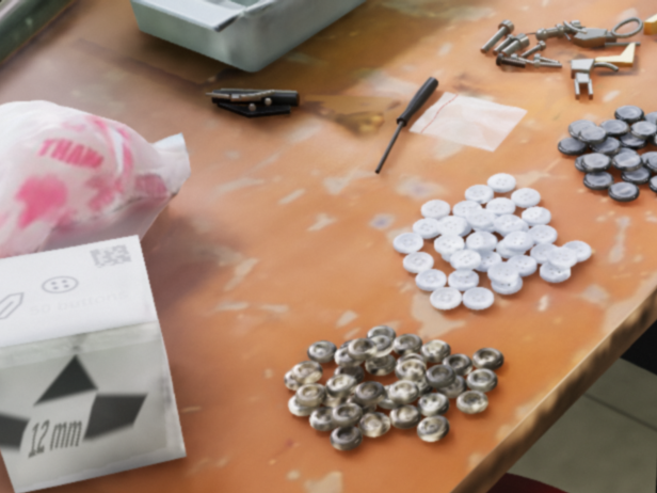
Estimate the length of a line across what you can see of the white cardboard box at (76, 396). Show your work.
Physical size: about 9.5 cm
Edges: (44, 251), (94, 477)
Size in the image = sqrt((94 - 44)^2 + (477 - 251)^2) = 231 px
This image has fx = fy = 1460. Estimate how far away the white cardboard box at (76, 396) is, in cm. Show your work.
Depth = focal length * physical size / size in the image = 1460 * 9.5 / 231 = 60.0 cm
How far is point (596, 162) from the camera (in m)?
0.739
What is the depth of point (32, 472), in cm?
59.0
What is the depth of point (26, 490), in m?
0.596
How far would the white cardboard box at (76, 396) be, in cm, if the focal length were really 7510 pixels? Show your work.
Depth = focal length * physical size / size in the image = 7510 * 9.5 / 231 = 308.9 cm
